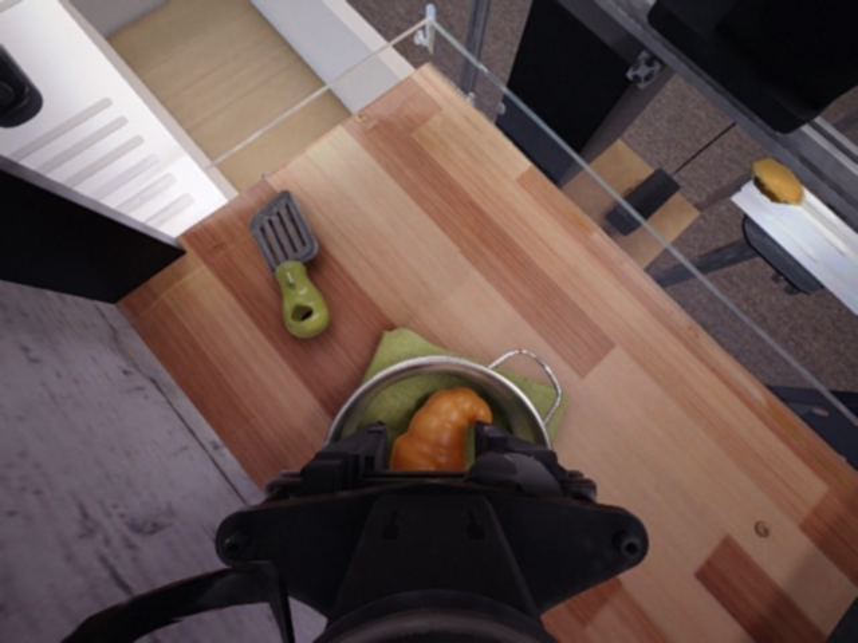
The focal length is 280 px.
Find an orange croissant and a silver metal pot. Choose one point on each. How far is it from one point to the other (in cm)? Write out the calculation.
Orange croissant: at (426, 437), depth ≈ 12.4 cm
Silver metal pot: at (354, 411), depth ≈ 12.4 cm
Difference in the image plane ≈ 3.4 cm
Depth difference = 12.4 − 12.4 = 0.0 cm
Straight-line distance = √(difference in the image plane² + depth difference²) = √(3.4² + 0.0²) = 3.4 cm
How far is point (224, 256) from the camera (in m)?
0.166
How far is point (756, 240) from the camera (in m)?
0.201
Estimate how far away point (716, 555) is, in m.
0.148
